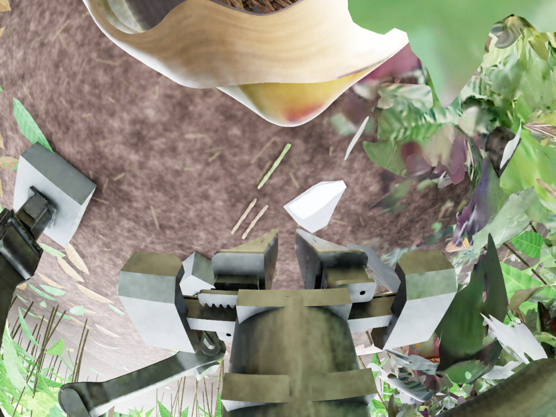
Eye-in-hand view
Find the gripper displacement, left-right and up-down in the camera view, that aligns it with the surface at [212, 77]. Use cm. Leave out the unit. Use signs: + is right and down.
[-5.8, -12.4]
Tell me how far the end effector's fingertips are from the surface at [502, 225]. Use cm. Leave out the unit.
33.8
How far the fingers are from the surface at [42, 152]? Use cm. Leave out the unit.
40.1
